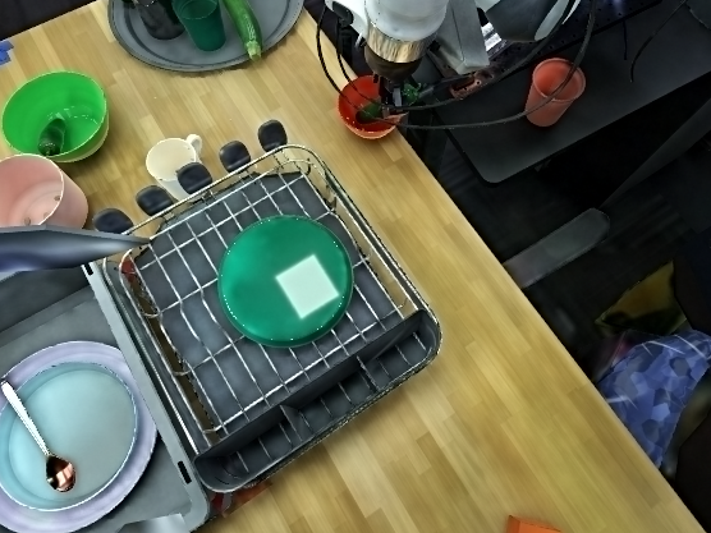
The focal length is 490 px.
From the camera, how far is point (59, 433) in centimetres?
67.8

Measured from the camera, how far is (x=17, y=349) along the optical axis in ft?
2.363

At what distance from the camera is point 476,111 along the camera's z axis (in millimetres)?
789

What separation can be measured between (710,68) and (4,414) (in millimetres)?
1209

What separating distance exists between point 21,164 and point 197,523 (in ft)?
1.874

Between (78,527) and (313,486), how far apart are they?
0.948 ft

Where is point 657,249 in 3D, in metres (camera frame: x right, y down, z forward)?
(0.959, -0.052, 1.494)

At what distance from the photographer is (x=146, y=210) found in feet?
2.180

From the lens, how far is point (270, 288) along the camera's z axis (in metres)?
0.651

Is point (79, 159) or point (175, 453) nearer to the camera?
point (175, 453)

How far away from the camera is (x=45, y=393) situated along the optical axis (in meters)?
0.695

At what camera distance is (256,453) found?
0.623 metres

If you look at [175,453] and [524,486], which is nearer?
[175,453]

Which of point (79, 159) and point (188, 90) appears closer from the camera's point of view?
point (79, 159)

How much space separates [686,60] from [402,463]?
32.19 inches

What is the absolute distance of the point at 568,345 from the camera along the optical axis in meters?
1.409

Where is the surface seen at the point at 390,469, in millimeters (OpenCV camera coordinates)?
(49, 273, 656)
